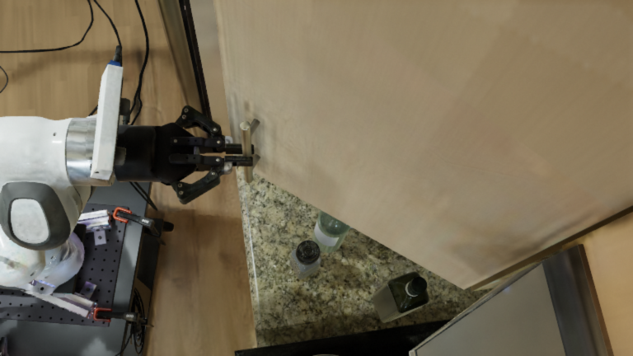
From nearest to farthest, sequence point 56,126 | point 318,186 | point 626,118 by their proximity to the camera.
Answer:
point 626,118 < point 56,126 < point 318,186

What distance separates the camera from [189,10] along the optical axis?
165.4 cm

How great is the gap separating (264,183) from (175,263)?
98.1 cm

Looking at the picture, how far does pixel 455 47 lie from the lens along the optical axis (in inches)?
18.57

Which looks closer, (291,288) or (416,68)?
(416,68)

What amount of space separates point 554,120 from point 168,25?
4.564 ft

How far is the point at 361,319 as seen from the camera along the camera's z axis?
1540 millimetres

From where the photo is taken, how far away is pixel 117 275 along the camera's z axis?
1.633 meters

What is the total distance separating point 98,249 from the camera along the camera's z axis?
1645mm

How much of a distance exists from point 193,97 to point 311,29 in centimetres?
163.6

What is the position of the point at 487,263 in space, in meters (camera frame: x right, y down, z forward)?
(0.218, 0.109, 0.830)

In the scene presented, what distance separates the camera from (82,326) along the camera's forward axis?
1593 mm

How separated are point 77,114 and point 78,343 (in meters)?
1.286

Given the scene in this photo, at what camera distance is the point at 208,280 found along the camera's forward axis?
2.454 metres

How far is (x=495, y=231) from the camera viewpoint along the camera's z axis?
0.727m

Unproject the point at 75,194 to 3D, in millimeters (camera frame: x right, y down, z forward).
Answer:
(-326, 23, 881)

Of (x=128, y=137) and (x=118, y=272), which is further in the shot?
(x=118, y=272)
